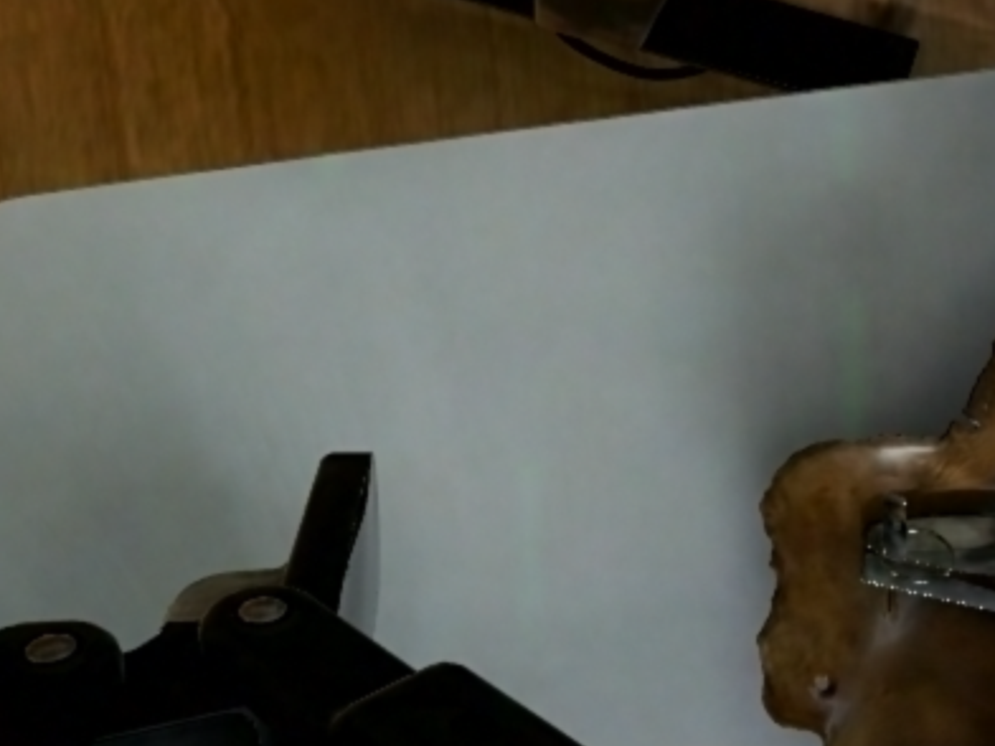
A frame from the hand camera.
Relative to the gripper's current aim, how far over and up or down is pixel (993, 633)? Say it as you would aloud.
Answer:
Two hundred two millimetres to the right, two hundred thirteen millimetres down.
Is pixel (432, 407) further left than the gripper is?
Answer:
Yes.
image from the wrist: is it up or down to get on pixel (79, 567)
Answer:
Down.
